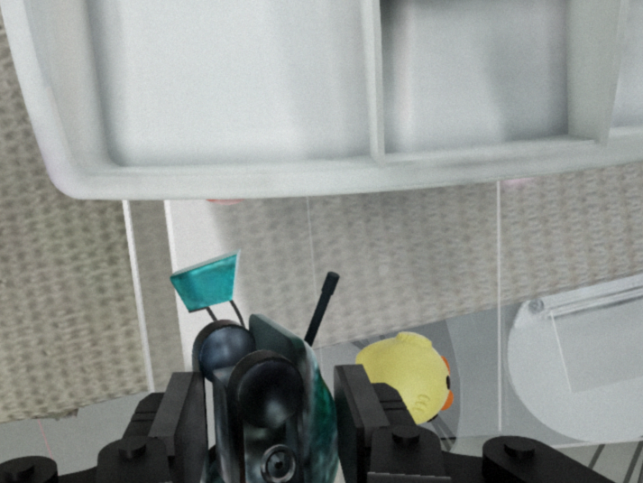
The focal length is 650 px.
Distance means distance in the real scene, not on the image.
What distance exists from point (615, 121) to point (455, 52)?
5.1cm

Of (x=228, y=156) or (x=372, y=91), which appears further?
(x=228, y=156)

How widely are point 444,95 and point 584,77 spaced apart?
38mm

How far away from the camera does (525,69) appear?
0.638 ft

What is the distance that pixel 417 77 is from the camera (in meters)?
0.194

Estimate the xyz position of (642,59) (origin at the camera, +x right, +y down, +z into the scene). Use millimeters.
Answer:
(92, -53, 195)

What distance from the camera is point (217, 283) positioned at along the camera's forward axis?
0.255 metres

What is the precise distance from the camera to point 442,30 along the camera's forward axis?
0.631ft

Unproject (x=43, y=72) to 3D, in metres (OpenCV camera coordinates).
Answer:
(-0.071, -0.043, 0.160)

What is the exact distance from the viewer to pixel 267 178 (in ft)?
0.583

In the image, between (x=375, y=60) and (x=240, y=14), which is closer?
(x=375, y=60)

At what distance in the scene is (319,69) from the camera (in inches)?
7.62

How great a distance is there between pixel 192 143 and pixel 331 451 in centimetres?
10.0

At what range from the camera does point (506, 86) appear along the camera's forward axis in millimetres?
195

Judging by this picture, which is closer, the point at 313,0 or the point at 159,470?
the point at 159,470

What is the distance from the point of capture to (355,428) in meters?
0.125

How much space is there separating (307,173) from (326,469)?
0.077 meters
